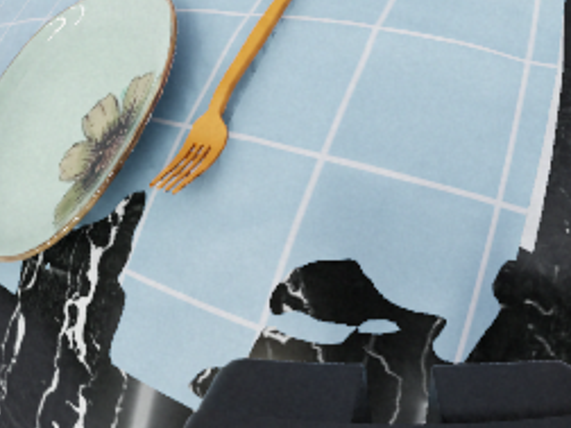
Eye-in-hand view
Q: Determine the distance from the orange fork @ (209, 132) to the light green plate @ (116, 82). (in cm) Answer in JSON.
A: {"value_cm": 8.6}
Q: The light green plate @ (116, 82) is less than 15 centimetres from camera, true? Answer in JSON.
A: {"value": false}
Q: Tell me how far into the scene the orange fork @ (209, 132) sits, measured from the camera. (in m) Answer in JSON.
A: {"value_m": 0.206}
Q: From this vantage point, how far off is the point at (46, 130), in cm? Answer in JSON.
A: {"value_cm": 24.8}
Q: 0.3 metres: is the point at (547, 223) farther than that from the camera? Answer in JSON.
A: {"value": false}
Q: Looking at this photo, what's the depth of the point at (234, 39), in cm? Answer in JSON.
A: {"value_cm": 22.9}
